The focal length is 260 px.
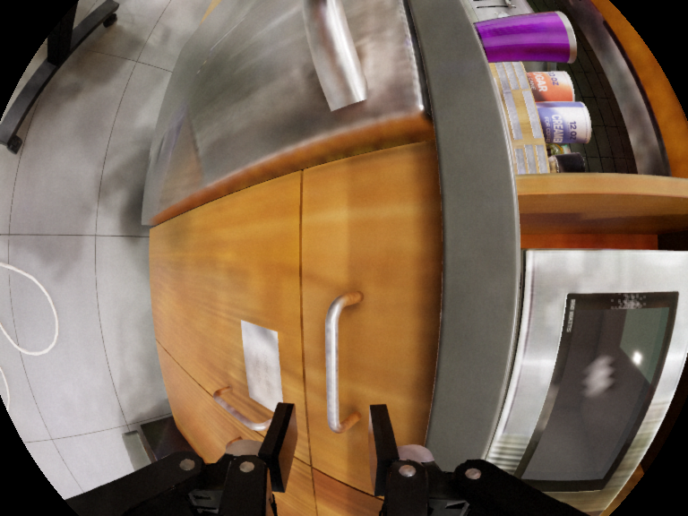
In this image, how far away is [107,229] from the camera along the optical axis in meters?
0.507

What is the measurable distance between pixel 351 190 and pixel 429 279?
0.082 m

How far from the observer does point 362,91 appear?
0.447 ft

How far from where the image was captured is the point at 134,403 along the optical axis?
524mm

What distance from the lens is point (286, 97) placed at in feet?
0.599

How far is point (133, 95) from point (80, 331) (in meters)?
0.736

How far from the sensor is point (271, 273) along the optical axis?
0.745 ft

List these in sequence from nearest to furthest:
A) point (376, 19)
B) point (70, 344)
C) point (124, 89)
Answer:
1. point (376, 19)
2. point (70, 344)
3. point (124, 89)

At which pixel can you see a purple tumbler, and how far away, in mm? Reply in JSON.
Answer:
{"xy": [537, 47], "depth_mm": 184}

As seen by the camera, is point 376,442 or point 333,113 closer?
point 376,442

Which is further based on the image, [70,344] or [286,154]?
[70,344]

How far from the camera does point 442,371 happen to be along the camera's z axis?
11.5 centimetres

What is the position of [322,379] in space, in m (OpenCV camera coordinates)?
(-0.017, 0.100, 0.194)

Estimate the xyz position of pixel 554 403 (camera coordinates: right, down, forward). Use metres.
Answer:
(0.238, 0.165, 0.185)

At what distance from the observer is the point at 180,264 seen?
1.234ft

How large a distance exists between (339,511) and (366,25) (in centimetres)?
46.9

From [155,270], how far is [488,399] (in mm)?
658

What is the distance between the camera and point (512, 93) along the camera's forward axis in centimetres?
29.9
